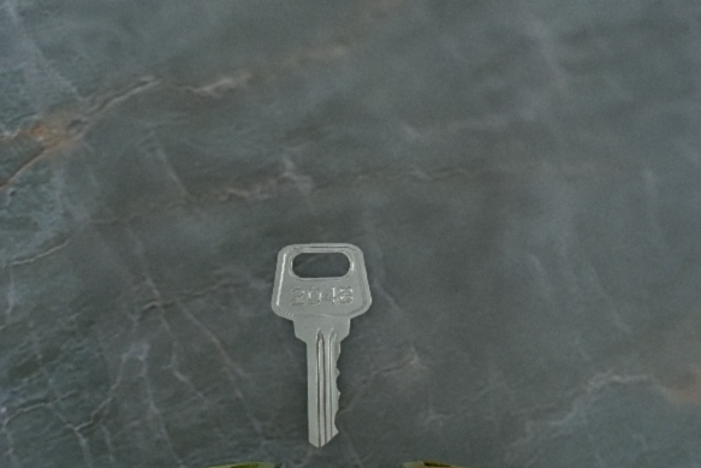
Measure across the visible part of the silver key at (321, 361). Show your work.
Real span: about 5.1 cm
Edge pixels: (321, 243), (321, 447)
Span in the image = 447 - 243 = 204 px
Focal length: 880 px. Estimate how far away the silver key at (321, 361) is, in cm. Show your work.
Distance = focal length * real span / span in the image = 880 * 5.1 / 204 = 22.0 cm
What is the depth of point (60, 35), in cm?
21.3
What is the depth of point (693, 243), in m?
0.24
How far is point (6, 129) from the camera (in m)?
0.21
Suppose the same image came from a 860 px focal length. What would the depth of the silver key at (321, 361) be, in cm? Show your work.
Distance = focal length * real span / span in the image = 860 * 5.1 / 204 = 21.5 cm
